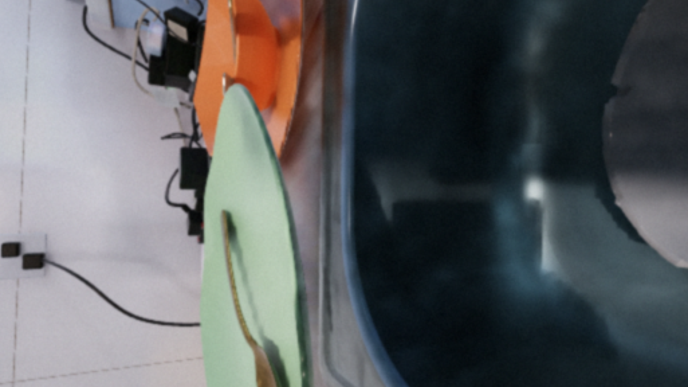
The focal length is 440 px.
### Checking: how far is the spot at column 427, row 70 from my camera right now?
About 363mm.

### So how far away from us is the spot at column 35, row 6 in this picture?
About 873mm.

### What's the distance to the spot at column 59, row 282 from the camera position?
About 896mm.

